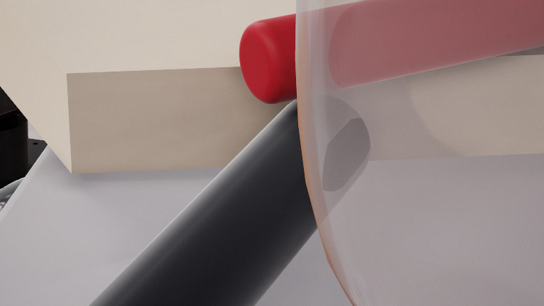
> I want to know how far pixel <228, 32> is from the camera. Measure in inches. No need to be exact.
It's about 22 inches away.
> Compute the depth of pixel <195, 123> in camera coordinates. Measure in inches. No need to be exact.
21 inches from the camera.
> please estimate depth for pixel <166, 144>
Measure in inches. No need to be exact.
About 21 inches.
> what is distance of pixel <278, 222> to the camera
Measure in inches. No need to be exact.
That's 18 inches.
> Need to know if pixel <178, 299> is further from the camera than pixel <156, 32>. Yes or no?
no
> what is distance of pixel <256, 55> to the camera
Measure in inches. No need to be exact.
Around 19 inches.
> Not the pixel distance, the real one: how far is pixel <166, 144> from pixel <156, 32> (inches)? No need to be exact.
About 2 inches, straight-line.
